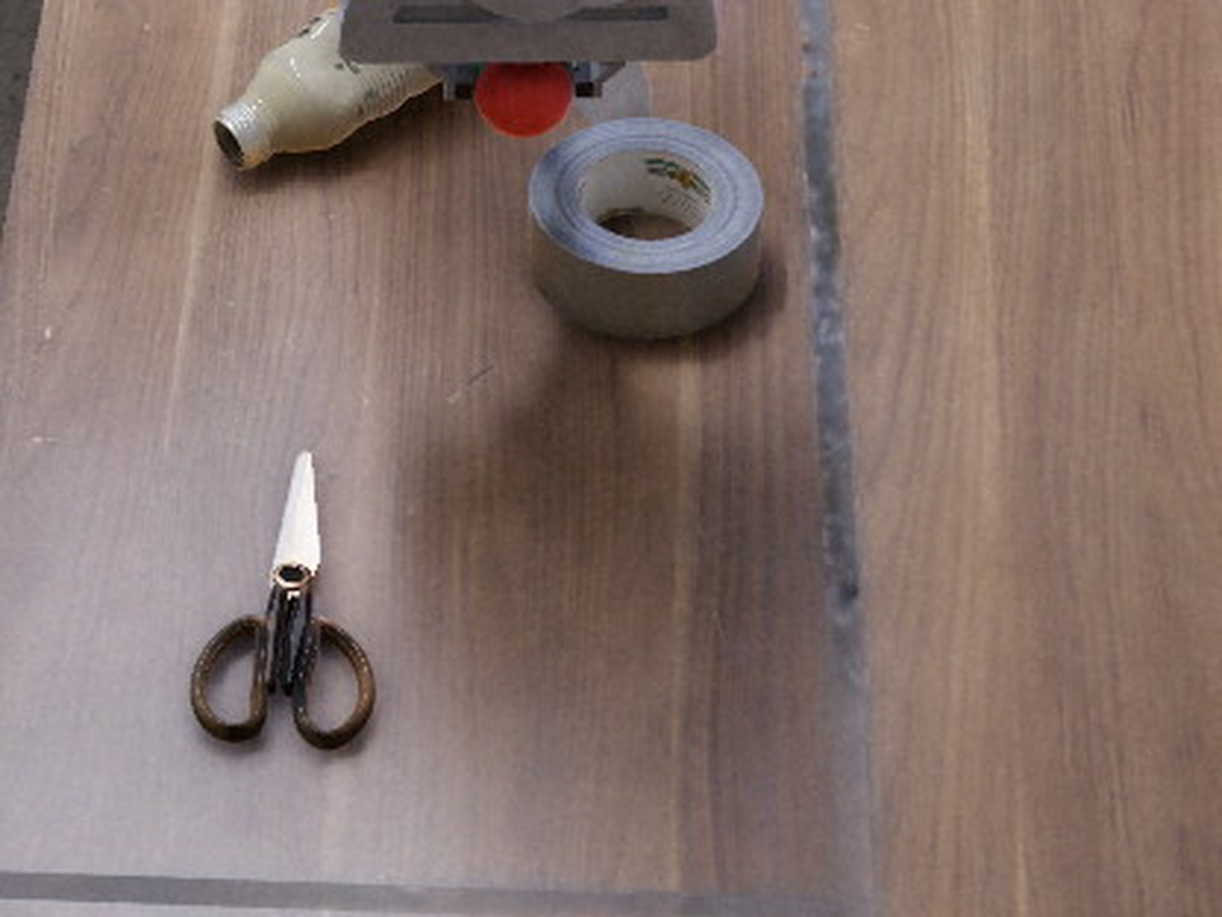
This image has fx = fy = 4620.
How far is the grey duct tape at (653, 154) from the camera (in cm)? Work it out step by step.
Real span ≈ 14.2 cm
Edge pixels: (550, 147), (737, 306)
Span in pixels = √((737 − 550)² + (306 − 147)²) = 245 px
Distance from the camera = focal length × real span ÷ span in pixels = 4620 × 14.2 ÷ 245 = 267.8 cm
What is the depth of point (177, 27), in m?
2.784
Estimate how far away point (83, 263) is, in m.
2.632
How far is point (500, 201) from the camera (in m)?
2.676
